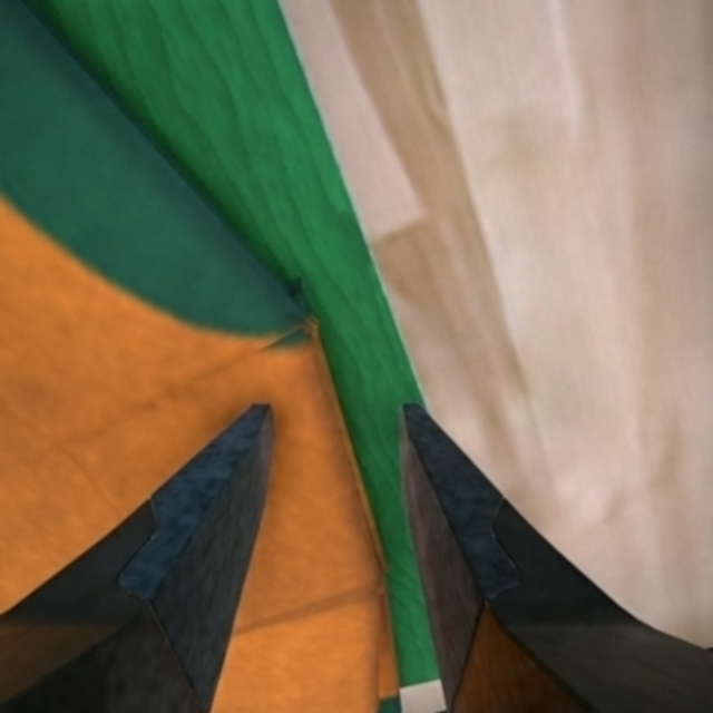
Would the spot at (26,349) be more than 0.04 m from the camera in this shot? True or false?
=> true
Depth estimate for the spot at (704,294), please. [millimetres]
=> 179 mm
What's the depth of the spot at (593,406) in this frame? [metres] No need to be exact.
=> 0.20 m
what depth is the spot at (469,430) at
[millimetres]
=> 206 mm
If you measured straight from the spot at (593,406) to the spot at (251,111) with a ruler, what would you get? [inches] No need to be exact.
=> 8 in
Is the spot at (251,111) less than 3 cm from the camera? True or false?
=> false
